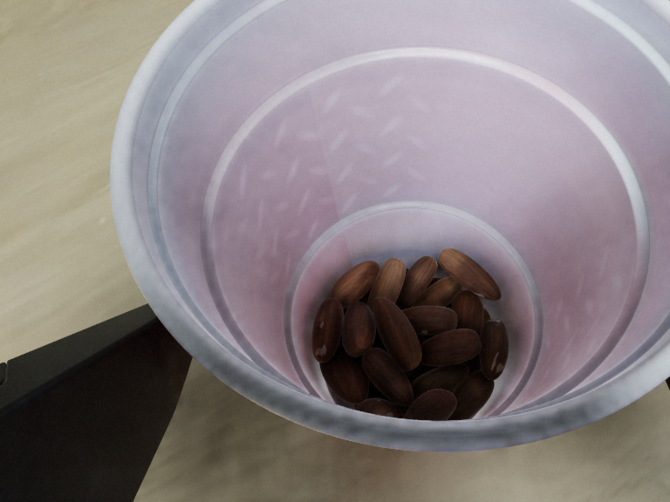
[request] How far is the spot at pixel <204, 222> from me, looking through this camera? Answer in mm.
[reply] 110 millimeters
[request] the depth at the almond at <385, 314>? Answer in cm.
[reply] 16.8 centimeters
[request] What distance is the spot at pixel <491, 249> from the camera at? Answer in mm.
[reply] 169 millimeters
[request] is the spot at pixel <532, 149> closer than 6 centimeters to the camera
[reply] No
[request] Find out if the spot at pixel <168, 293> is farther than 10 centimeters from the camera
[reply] No
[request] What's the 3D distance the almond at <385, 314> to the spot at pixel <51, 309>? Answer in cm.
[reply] 12.7 centimeters
